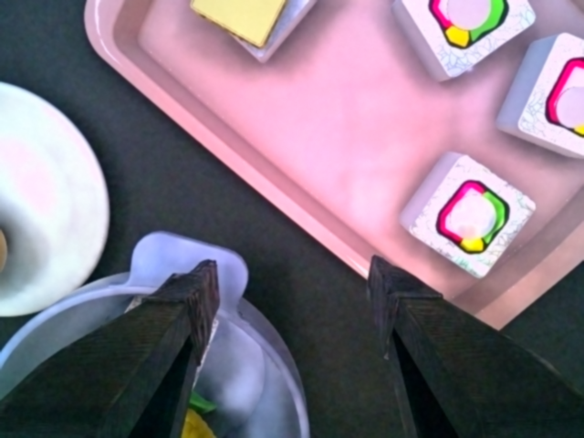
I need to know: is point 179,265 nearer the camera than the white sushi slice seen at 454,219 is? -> Yes.
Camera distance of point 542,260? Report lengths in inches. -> Looks like 8.2 in.
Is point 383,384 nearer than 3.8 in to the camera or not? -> No.
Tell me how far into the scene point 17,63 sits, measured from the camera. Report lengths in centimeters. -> Point 17,63 sits about 20.3 cm away.
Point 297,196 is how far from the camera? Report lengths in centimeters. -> The depth is 20.6 cm.
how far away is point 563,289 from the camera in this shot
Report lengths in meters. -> Maybe 0.225 m.
